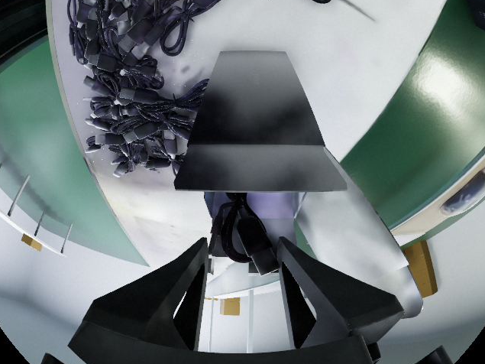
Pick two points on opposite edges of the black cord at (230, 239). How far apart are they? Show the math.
Physical size ~ 3.6 cm
Edges: (208, 249), (264, 225)
Size in pixels = sqrt((264 - 208)**2 + (249 - 225)**2) = 61 px
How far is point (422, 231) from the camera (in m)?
0.56
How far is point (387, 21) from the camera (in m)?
0.12
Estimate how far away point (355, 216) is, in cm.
6.8
